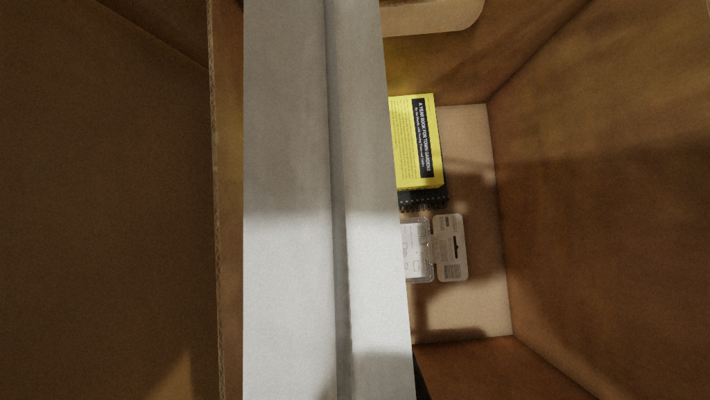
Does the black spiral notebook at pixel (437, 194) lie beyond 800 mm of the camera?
no
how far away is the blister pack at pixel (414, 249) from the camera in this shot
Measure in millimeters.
The depth is 367 mm.
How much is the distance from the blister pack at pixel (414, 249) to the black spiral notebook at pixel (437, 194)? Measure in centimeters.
It's about 9.3 cm.
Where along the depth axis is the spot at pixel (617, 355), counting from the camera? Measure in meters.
Somewhere near 0.221 m.
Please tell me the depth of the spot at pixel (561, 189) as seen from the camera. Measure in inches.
It's about 10.5 in away.
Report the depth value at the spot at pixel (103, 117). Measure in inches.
About 5.8 in.
